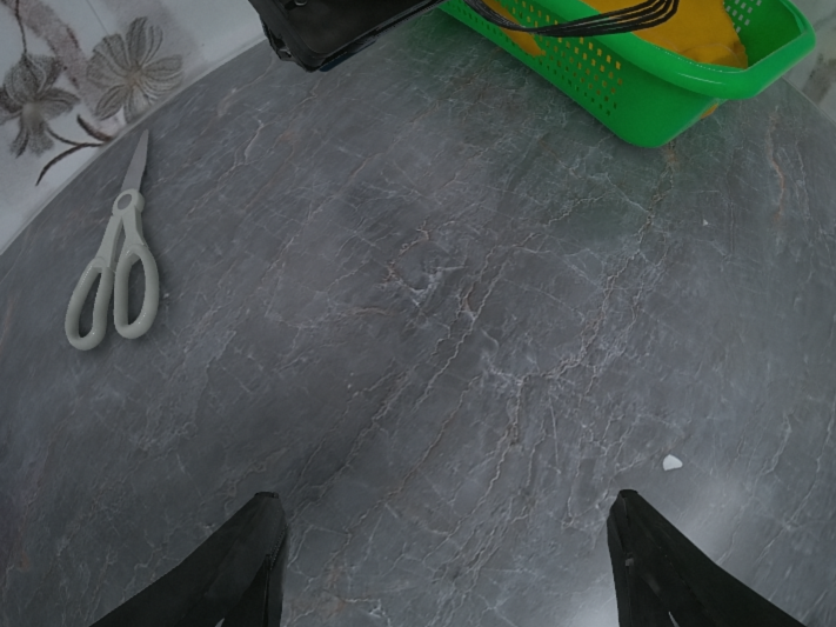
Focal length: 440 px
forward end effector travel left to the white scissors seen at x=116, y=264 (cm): 18.6
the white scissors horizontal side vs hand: left
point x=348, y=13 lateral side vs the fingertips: left
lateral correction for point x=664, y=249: right
